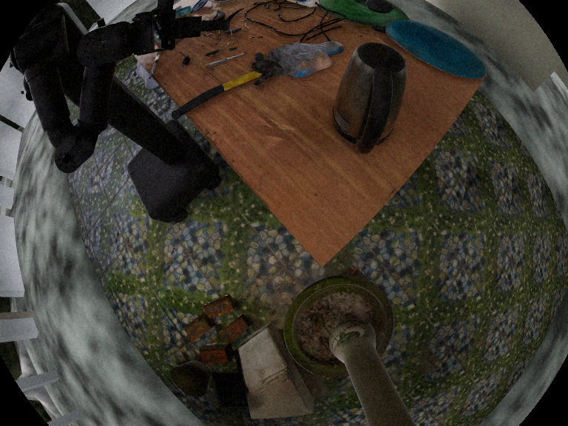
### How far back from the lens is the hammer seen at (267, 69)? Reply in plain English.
Its depth is about 504 mm.

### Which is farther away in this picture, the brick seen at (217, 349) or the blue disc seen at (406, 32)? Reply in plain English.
The brick is the more distant one.

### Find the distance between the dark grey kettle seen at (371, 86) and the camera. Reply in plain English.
Close to 296 mm.

